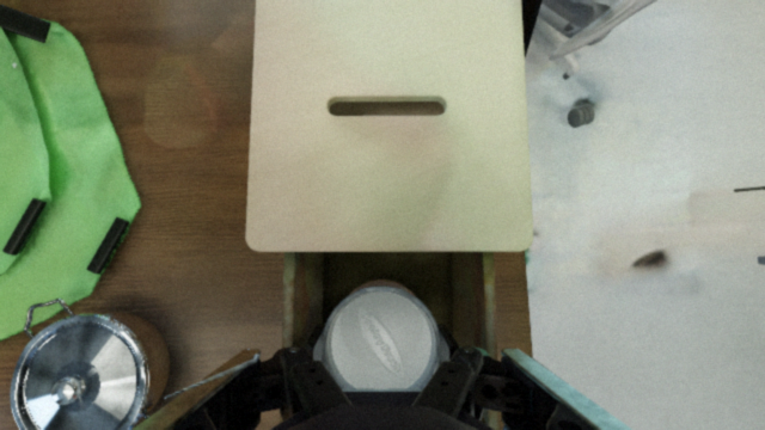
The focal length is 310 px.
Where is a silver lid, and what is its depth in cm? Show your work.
Position in the image: (60, 374)
Edges: (14, 372), (147, 372)
Size in the image = 147 - 14 = 133 px
Real size ~ 9.7 cm
Distance from the camera = focal length * real size / size in the image = 310 * 9.7 / 133 = 22.6 cm
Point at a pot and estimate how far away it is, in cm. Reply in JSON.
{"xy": [159, 369], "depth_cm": 23.9}
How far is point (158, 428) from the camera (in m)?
0.085
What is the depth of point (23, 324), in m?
0.257
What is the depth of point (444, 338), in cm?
15.7
